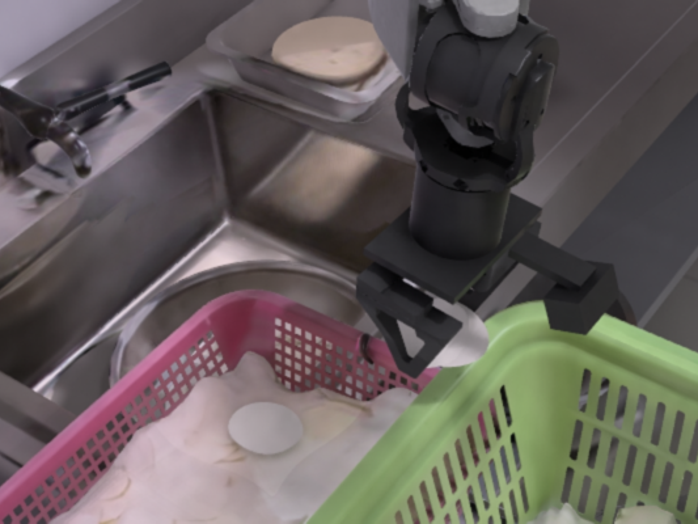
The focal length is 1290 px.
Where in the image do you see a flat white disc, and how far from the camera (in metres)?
[279, 429], 1.078 metres

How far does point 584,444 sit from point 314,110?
2.533 ft

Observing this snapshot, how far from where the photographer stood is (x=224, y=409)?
3.643 feet

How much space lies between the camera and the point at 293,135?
5.367 feet

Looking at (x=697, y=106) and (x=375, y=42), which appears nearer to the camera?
(x=375, y=42)

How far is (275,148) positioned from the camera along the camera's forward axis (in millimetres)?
1675

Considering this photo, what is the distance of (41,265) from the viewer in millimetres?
1537

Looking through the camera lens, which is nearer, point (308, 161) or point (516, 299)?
point (308, 161)

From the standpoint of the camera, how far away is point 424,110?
2.473 ft

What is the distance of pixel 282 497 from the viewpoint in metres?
1.025

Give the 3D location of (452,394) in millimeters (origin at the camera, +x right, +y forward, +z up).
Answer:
(71, 888, -92)

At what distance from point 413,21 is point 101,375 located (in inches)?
38.80

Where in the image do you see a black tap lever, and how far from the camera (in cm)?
[161, 72], 149.5 cm

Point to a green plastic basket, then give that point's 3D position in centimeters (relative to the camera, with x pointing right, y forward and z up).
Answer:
(548, 360), at (14.6, 94.4, -7.3)

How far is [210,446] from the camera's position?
1081 mm

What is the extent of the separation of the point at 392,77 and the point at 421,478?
2.587 ft

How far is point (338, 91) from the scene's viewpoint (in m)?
1.552

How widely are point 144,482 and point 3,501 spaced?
0.375ft

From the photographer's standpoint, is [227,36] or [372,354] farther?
[227,36]

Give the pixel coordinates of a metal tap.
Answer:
[68, 139]

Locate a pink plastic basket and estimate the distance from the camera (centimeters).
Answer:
(238, 318), 112.4 centimeters

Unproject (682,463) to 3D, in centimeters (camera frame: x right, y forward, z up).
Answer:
(23.9, 91.8, -14.4)
